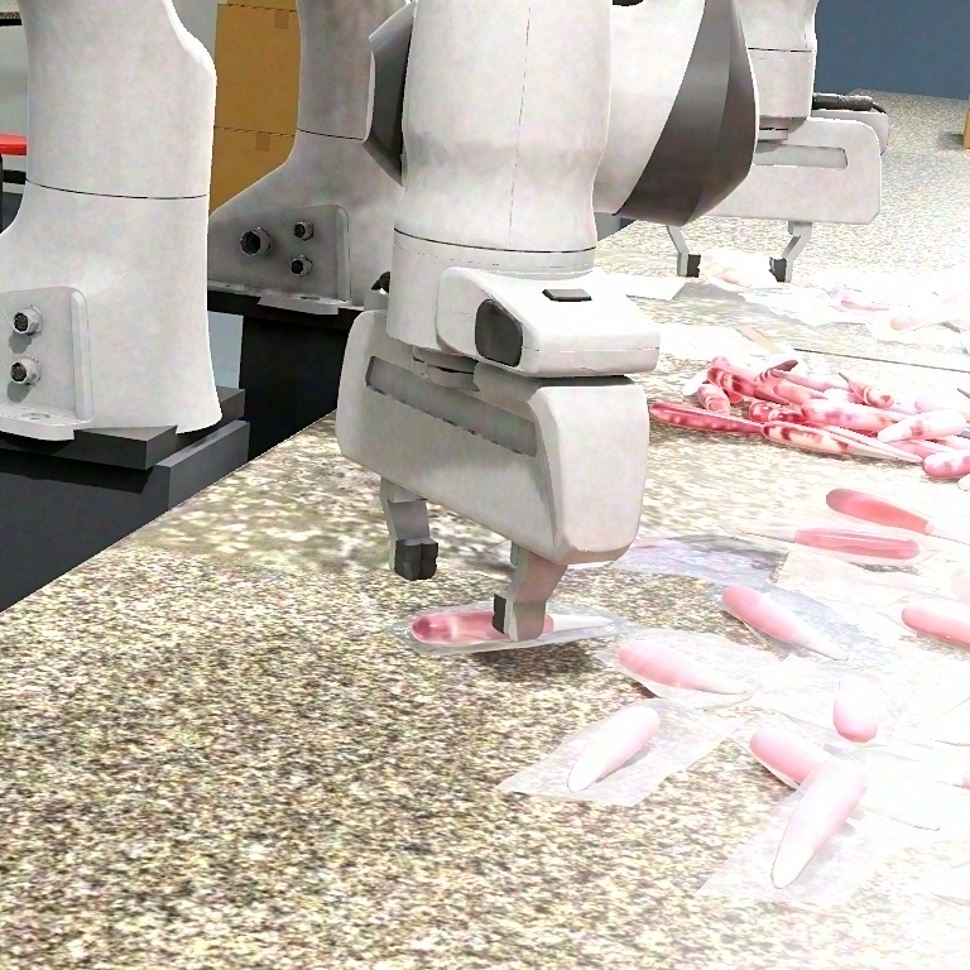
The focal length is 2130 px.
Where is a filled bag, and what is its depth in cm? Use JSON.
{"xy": [831, 537], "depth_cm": 115.2}
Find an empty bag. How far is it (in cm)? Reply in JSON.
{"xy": [712, 565], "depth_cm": 107.5}
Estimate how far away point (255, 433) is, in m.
1.798
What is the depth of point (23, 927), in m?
0.670
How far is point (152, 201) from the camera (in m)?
1.253
